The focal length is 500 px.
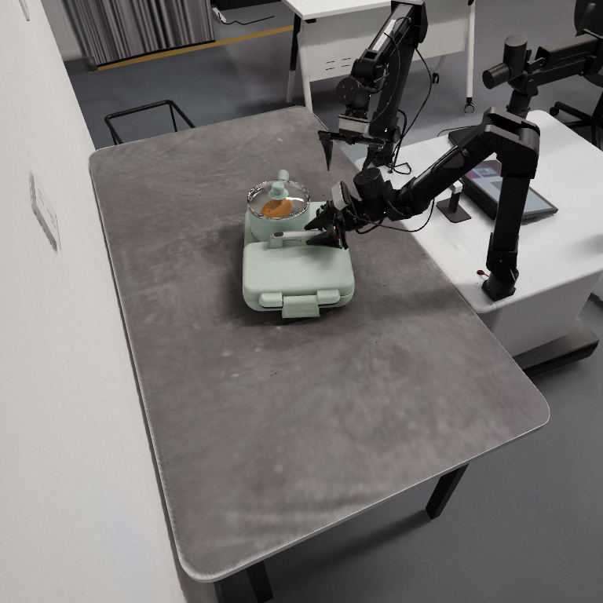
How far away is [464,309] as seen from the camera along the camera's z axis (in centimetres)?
118.5

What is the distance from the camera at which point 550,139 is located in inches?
63.40

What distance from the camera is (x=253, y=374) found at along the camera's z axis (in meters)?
1.076

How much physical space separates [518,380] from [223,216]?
0.879 metres

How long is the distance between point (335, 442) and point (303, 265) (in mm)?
410

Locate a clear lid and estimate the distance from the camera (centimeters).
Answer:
(263, 200), 121.9 centimeters

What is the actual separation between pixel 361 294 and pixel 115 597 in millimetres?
879

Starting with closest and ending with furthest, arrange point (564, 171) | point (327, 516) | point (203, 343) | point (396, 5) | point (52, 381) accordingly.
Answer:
1. point (52, 381)
2. point (327, 516)
3. point (203, 343)
4. point (396, 5)
5. point (564, 171)

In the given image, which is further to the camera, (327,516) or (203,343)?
(203,343)

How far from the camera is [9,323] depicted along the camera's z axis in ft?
1.330

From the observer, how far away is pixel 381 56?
4.019 ft

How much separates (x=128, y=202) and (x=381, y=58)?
81.1 cm

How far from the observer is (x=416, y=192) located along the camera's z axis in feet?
3.446

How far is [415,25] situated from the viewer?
132.5 cm

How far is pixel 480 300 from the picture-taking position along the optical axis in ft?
3.927

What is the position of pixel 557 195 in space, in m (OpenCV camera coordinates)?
(0.730, -0.301, 1.428)

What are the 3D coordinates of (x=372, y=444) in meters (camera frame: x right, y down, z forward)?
(0.137, 0.277, 0.965)

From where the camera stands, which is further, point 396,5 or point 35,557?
point 396,5
